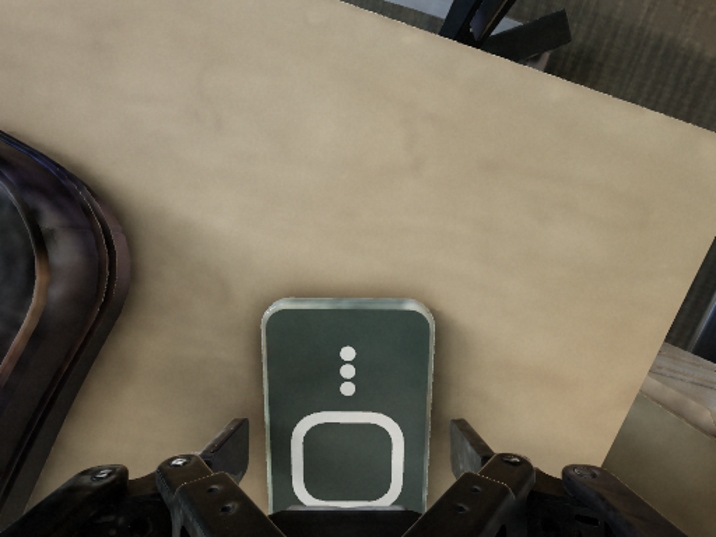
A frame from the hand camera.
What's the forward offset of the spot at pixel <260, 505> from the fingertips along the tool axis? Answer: Around 13mm
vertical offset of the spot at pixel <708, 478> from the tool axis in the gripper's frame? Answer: Down 103mm
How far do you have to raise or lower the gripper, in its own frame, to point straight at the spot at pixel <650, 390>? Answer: Down 46mm
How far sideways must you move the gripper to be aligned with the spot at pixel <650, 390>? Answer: Right 341mm
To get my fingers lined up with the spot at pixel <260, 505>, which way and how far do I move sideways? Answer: Left 45mm
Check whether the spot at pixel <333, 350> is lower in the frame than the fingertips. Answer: No
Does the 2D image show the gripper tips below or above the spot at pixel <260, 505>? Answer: Above
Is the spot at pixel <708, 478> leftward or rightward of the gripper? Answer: Right
